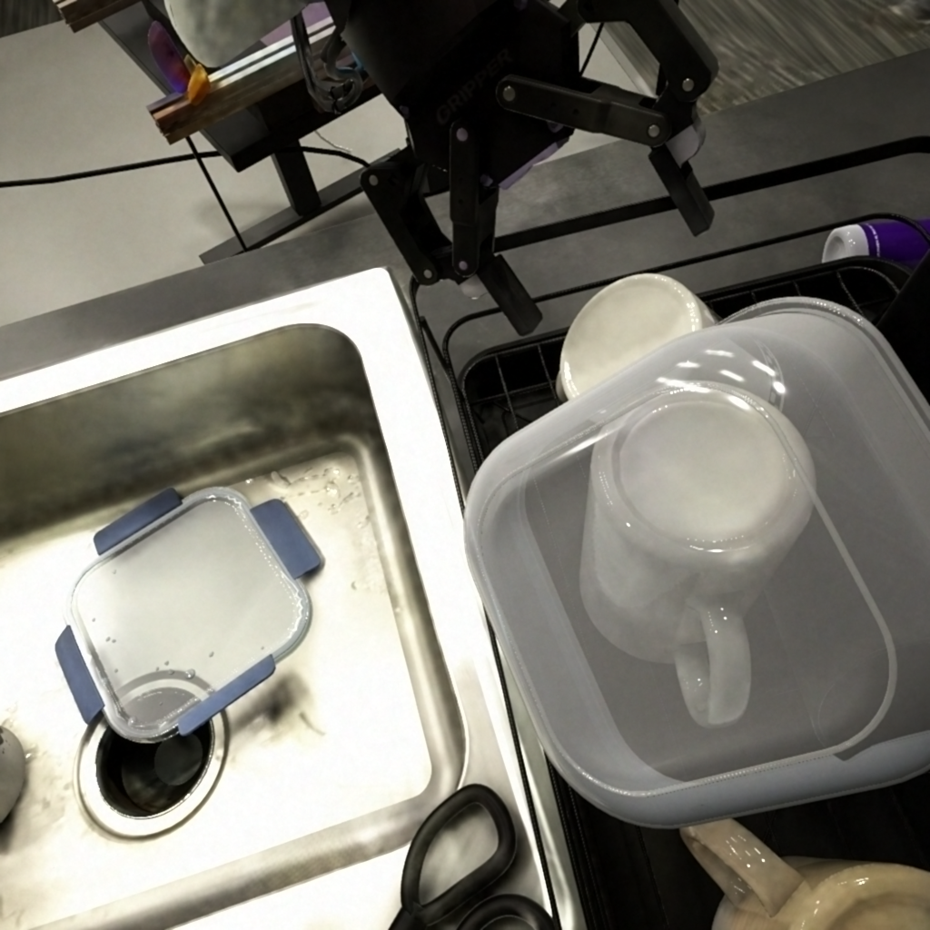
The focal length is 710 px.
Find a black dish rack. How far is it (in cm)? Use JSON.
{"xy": [446, 357], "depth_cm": 40.0}
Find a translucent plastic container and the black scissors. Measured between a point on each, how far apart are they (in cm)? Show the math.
Translucent plastic container: at (756, 607), depth ≈ 20.7 cm
Black scissors: at (429, 829), depth ≈ 34.9 cm
Difference across the image ≈ 17.1 cm
Depth difference = 34.9 - 20.7 = 14.2 cm
Straight-line distance = √(difference across the image² + depth difference²) = √(17.1² + 14.2²) = 22.2 cm
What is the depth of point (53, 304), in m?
1.83
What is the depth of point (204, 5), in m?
0.24
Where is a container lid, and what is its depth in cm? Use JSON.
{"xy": [166, 666], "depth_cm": 53.9}
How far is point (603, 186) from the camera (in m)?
0.57
